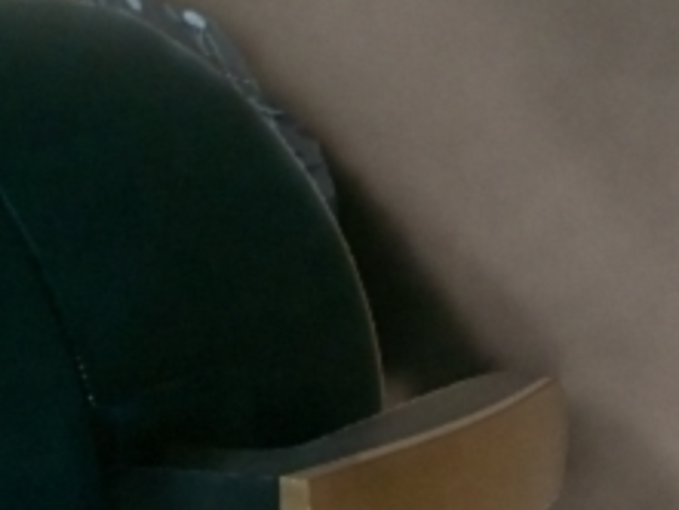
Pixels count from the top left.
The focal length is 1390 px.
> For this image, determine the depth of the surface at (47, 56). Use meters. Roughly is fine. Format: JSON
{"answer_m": 0.31}
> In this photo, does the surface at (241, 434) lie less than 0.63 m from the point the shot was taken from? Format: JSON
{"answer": true}
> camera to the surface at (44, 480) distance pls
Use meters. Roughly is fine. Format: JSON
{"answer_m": 0.24}
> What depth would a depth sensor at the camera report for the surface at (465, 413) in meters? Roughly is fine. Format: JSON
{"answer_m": 0.29}
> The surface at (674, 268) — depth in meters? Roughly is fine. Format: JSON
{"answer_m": 0.34}
